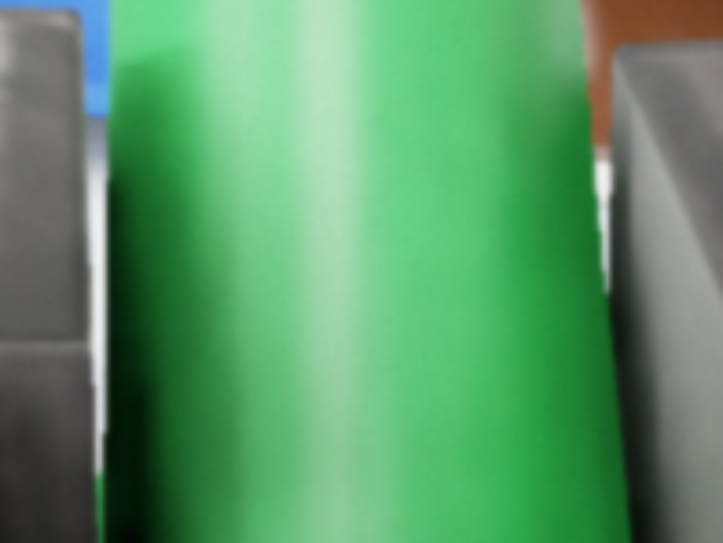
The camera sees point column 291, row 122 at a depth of 7.0 centimetres.
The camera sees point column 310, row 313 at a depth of 6.7 centimetres.
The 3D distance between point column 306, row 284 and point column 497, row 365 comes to 0.5 centimetres.
